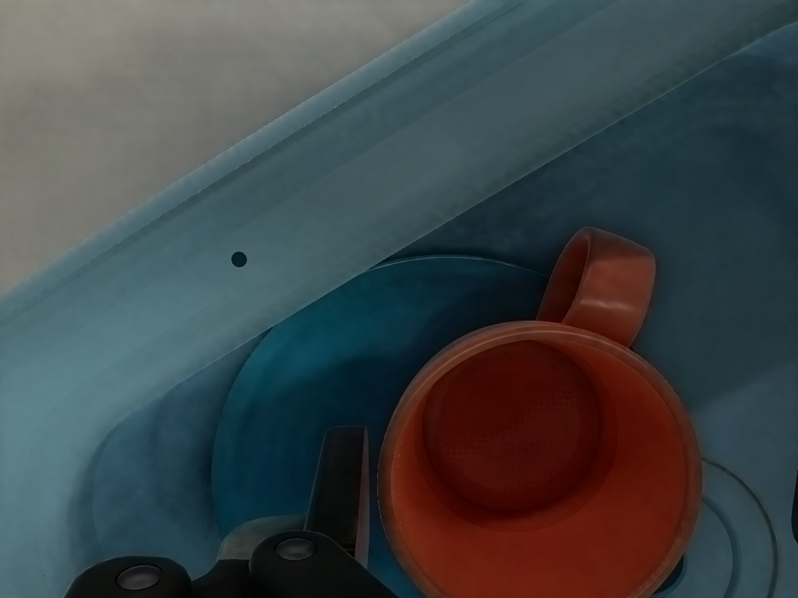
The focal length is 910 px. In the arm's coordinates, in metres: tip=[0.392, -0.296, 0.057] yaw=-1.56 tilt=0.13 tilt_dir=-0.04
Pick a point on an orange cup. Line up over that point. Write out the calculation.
Orange cup: pixel (573, 491)
Spot straight below the gripper: (542, 400)
Offset right in the picture: about 0.007 m
Offset up in the picture: about -0.020 m
Picture right, in the arm's axes = (cos(yaw), sin(yaw)) = (cos(-1.56), sin(-1.56)) = (0.011, -1.000)
Picture up, in the arm's axes = (-sin(yaw), cos(yaw)) = (1.000, 0.011)
Move = offset right * picture right + offset up * picture up = 0.007 * (0.011, -1.000) + (-0.020) * (1.000, 0.011) = (-0.020, -0.007) m
New position = tip + move = (0.392, -0.296) + (-0.020, -0.007) = (0.372, -0.303) m
Distance to move = sqrt((-0.020)^2 + (-0.007)^2) = 0.021 m
Lined up before the move (within 0.02 m)? 0.021 >= 0.02, so no
